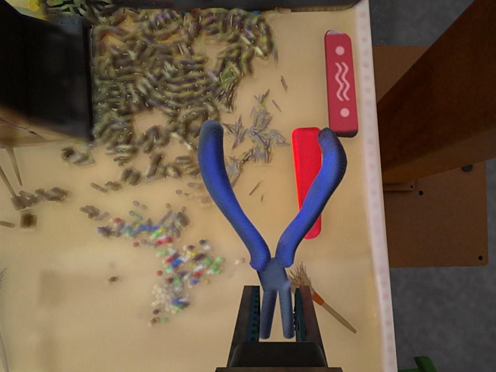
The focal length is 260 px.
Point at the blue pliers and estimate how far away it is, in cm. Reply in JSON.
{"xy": [276, 278], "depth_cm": 14.7}
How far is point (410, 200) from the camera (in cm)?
65.5
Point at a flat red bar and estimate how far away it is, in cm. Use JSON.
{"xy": [341, 100], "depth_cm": 19.3}
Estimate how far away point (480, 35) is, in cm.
25.5
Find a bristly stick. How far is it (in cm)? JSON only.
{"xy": [295, 283], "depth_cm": 18.9}
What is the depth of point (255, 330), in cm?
12.0
